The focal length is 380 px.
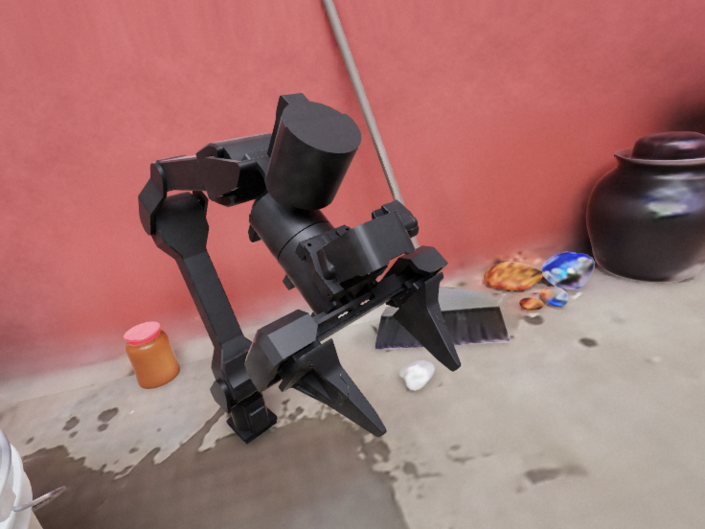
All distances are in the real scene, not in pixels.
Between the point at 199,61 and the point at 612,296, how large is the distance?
100.1 centimetres

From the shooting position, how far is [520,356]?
28.78 inches

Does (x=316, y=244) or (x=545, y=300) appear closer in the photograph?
(x=316, y=244)

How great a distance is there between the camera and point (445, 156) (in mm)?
913

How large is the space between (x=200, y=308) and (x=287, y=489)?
0.928 feet

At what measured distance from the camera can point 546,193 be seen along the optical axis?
101.0 centimetres

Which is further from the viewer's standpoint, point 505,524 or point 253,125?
point 253,125

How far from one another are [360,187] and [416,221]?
627 mm

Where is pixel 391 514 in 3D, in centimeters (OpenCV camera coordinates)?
(4.9, 31.5, 48.1)

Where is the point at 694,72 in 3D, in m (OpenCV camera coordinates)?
(0.852, -0.477, 1.001)

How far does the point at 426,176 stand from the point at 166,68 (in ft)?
1.92

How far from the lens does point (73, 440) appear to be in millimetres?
650

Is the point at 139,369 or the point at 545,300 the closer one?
the point at 139,369

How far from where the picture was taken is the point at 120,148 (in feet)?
2.44

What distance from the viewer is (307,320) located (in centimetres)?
25.5

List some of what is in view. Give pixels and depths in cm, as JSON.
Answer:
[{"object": "white crumpled tissue", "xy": [417, 377], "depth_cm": 68.6}, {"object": "blue packet", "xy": [569, 272], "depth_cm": 91.0}, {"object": "dark jar", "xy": [655, 183], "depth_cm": 83.8}]

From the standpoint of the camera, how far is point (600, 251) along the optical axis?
0.97 metres

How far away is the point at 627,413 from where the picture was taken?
588 mm
